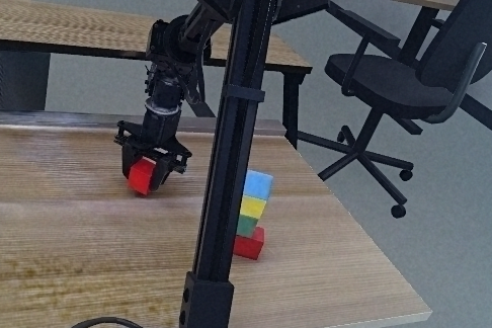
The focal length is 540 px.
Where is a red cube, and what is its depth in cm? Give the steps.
Pixel: (135, 182)
Opposite edges: (137, 191), (144, 158)
Apparent size = sqrt((144 - 137)^2 + (191 - 158)^2) = 34 px
Actual size: about 4.3 cm
Distance = focal length * actual size / apparent size = 540 * 4.3 / 34 = 68.3 cm
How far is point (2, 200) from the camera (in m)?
0.62
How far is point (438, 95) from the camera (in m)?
2.16
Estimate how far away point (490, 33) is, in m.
1.87
